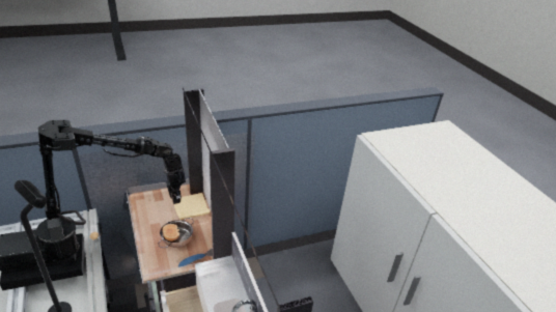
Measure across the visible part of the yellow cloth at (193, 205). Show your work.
Real size ≈ 10.5 cm
Opposite edges: (175, 209), (206, 203)
Size in pixels = sqrt((206 - 175)^2 + (209 - 203)^2) = 32 px
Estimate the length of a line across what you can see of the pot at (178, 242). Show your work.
Real size ≈ 10.0 cm
Opposite edges: (160, 232), (192, 232)
Size in pixels = 192 - 160 = 32 px
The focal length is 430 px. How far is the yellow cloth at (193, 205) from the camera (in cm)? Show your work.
Distance from the camera = focal length * real size / size in pixels = 430 * 10.5 / 32 = 141.1 cm
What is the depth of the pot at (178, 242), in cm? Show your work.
Distance from the camera = focal length * real size / size in pixels = 430 * 10.0 / 32 = 134.4 cm
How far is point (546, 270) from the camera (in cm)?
109.3
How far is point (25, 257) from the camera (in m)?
1.146
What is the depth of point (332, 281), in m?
1.912
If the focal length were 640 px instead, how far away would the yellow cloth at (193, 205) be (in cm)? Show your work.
Distance from the camera = focal length * real size / size in pixels = 640 * 10.5 / 32 = 210.0 cm
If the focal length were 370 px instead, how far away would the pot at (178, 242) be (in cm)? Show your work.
Distance from the camera = focal length * real size / size in pixels = 370 * 10.0 / 32 = 115.6 cm
